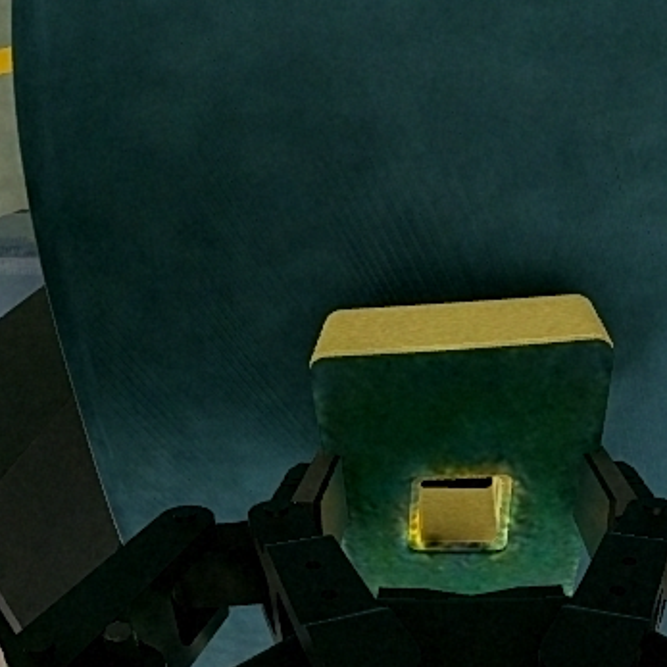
> What distance separates the spot at pixel (298, 666) from the camera?
about 79 millimeters
> What distance separates the spot at pixel (135, 185) from the camera?
about 175 millimeters
> What distance separates the spot at pixel (110, 229) from the camera?
about 183 millimeters
> What distance separates the spot at pixel (56, 204) from the camera?
about 183 millimeters
> What distance separates the spot at pixel (600, 348) from the camera?
about 132 millimeters
> What distance separates the spot at pixel (614, 483) from the camera?
about 127 millimeters
